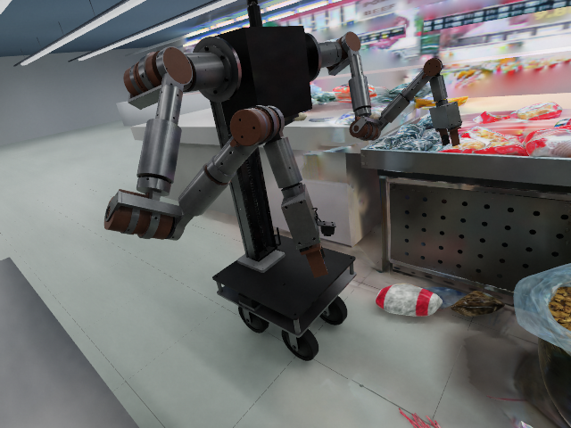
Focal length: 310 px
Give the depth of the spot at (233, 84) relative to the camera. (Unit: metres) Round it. 0.9 metres
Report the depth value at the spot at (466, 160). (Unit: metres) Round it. 1.3 metres
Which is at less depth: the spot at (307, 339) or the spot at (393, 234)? the spot at (307, 339)
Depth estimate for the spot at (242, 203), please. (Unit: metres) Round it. 1.4 metres
